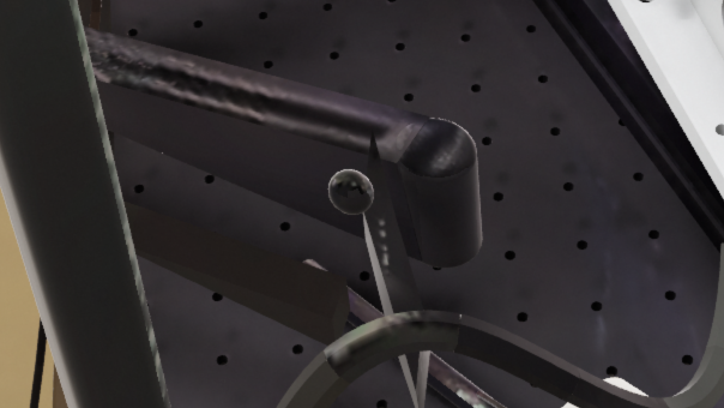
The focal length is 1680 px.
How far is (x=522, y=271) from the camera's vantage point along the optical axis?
0.681m

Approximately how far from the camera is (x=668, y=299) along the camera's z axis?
0.676 m

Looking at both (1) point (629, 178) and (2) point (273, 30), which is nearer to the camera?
(1) point (629, 178)

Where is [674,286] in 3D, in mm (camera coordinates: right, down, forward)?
(125, 33, 673)

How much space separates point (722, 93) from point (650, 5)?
5.6 cm

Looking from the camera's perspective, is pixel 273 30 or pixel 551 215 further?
pixel 273 30

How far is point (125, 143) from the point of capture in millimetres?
734

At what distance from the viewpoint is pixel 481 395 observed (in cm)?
63.0

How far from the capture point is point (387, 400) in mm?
648

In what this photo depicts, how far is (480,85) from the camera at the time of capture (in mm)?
743

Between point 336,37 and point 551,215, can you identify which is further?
point 336,37

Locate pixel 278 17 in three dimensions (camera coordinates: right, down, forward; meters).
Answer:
(-0.038, -0.086, 0.775)

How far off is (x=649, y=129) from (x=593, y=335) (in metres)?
0.100

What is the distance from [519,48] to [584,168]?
7.4 centimetres

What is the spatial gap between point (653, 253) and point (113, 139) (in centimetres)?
24.2

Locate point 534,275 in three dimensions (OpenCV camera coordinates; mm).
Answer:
(70, 29, 680)

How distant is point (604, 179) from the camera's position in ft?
2.321

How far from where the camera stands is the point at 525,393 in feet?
2.122

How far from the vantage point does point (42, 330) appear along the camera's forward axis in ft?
2.573

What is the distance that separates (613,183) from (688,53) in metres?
0.066

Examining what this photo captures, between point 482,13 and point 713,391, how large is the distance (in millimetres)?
277
